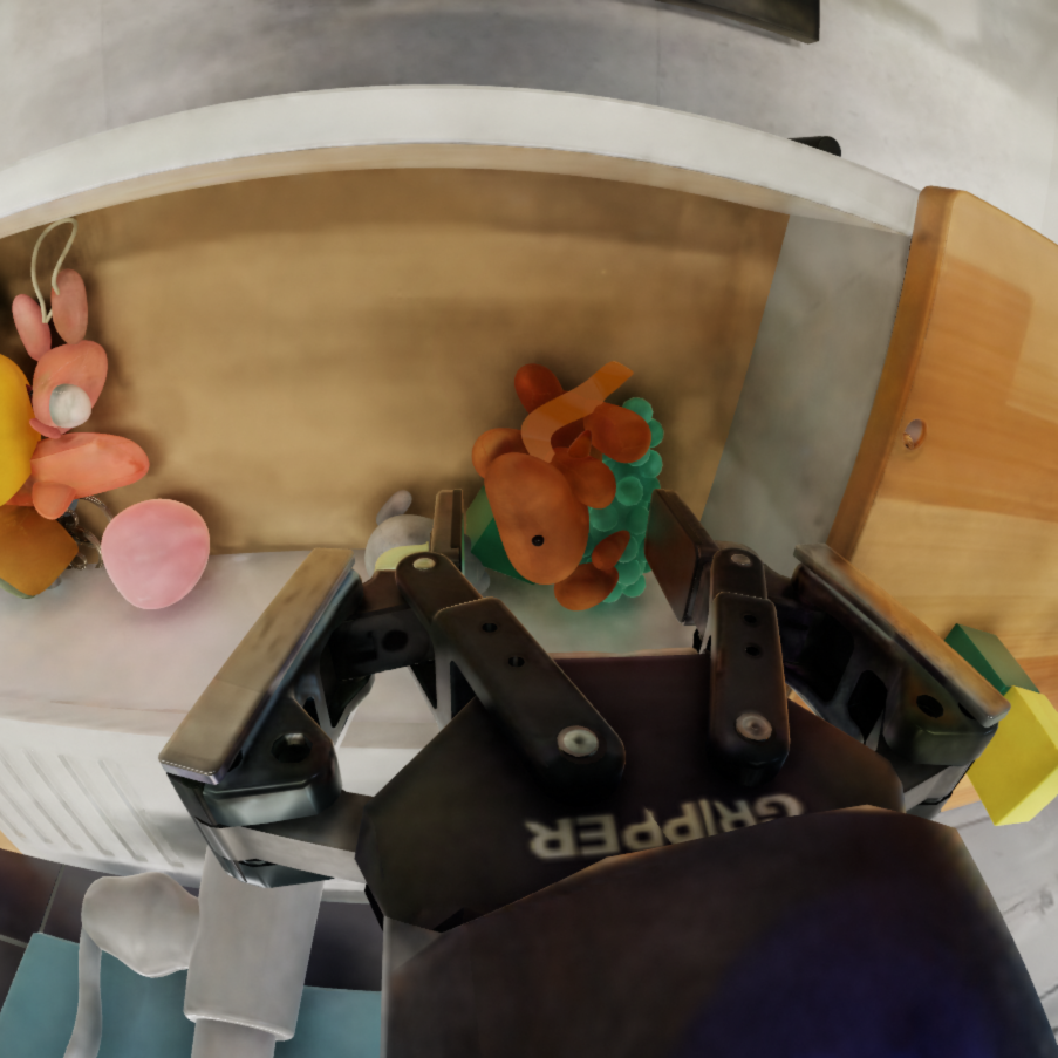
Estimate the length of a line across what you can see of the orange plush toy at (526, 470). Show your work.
Real size ≈ 4.4 cm
Edge pixels: (472, 459), (616, 490)
Apparent size = √((616 - 472)² + (490 - 459)²) = 147 px
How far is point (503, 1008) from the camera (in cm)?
3.7
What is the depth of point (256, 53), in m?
0.408
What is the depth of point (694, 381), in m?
0.188
